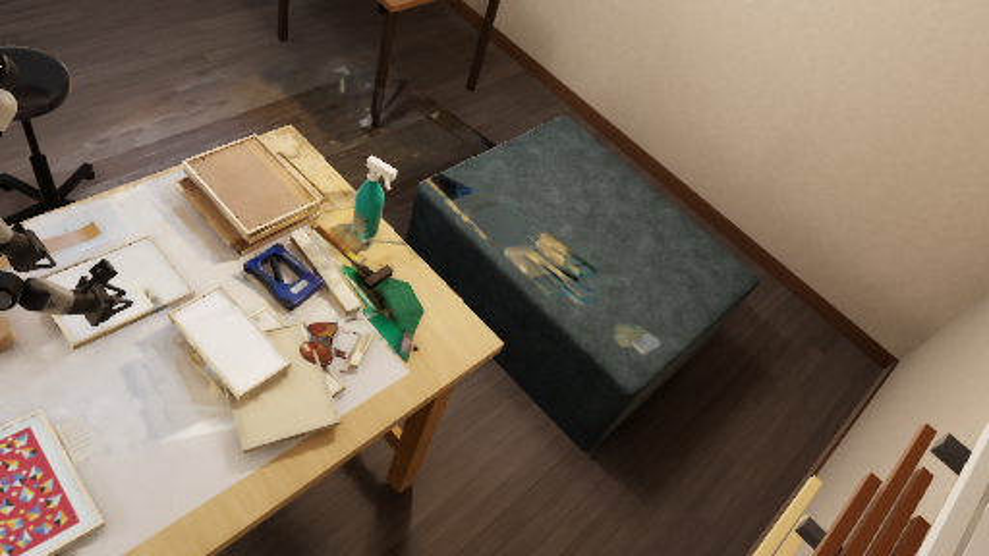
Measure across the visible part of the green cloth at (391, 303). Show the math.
Real size: about 15.6 cm
Opposite edges: (366, 318), (414, 291)
Apparent size = sqrt((414 - 366)^2 + (318 - 291)^2) = 55 px
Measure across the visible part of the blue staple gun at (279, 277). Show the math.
Real size: about 11.8 cm
Opposite edges: (266, 291), (297, 260)
Apparent size = sqrt((297 - 266)^2 + (291 - 260)^2) = 44 px
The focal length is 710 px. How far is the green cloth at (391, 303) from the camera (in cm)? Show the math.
Depth = focal length * real size / apparent size = 710 * 15.6 / 55 = 201.4 cm
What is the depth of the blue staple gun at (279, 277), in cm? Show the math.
Depth = focal length * real size / apparent size = 710 * 11.8 / 44 = 190.4 cm
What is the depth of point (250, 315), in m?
1.762
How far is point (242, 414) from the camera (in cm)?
159.0
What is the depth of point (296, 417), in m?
1.616
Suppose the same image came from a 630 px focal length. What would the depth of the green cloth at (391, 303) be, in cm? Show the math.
Depth = focal length * real size / apparent size = 630 * 15.6 / 55 = 178.7 cm
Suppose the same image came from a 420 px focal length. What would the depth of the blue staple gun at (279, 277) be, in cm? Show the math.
Depth = focal length * real size / apparent size = 420 * 11.8 / 44 = 112.6 cm
